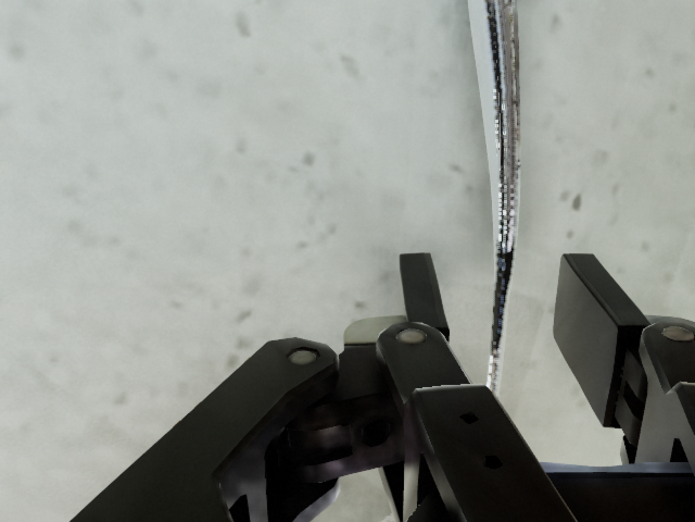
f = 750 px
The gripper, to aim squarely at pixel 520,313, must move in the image down.
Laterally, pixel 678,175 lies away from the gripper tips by 5 cm to the right.
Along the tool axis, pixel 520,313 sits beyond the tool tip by 2 cm.
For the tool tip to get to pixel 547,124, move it 1 cm to the right, 3 cm up and 2 cm forward.
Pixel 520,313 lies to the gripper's right.
